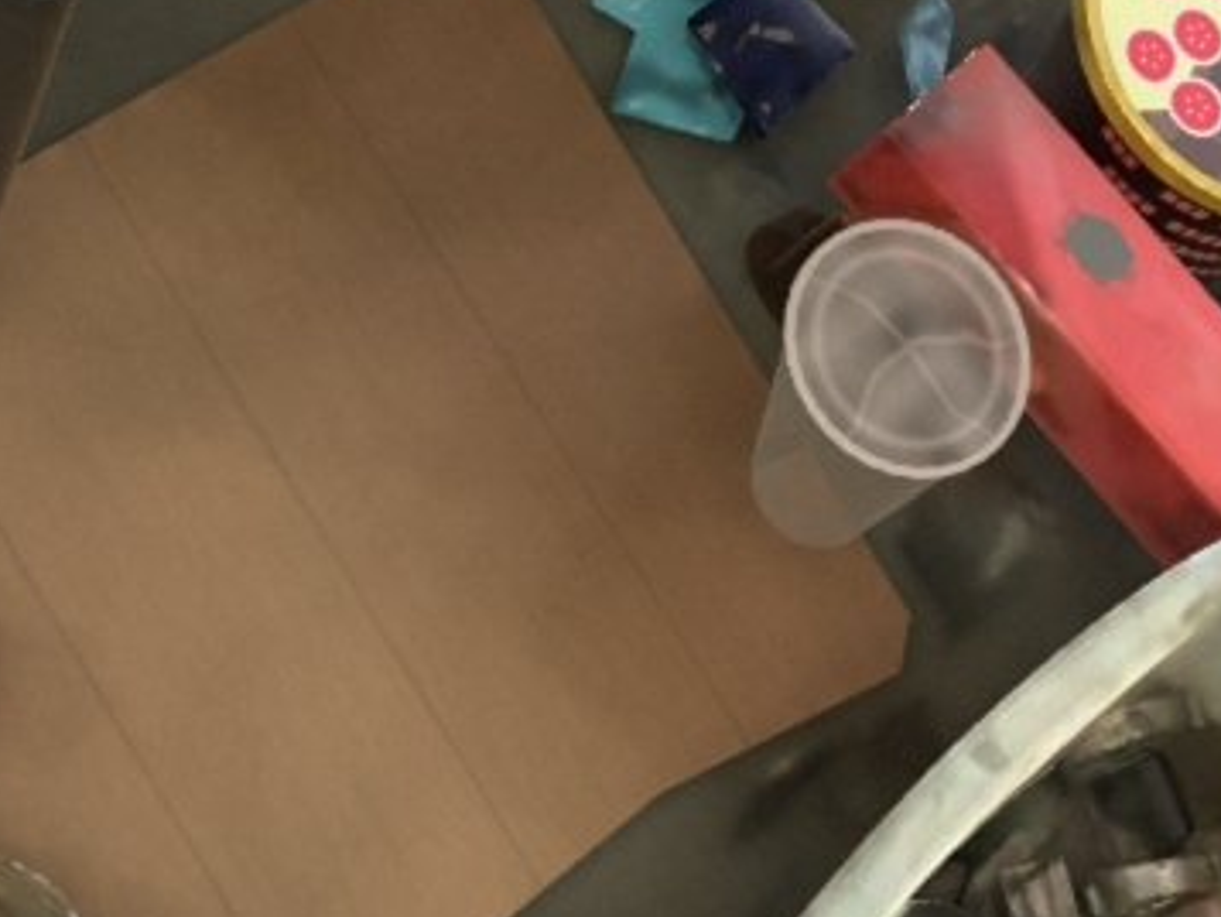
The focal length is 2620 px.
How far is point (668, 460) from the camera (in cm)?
110.4
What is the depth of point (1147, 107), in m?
1.062
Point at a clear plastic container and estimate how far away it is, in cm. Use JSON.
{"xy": [894, 316], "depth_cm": 98.0}
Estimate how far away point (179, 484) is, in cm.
102.6
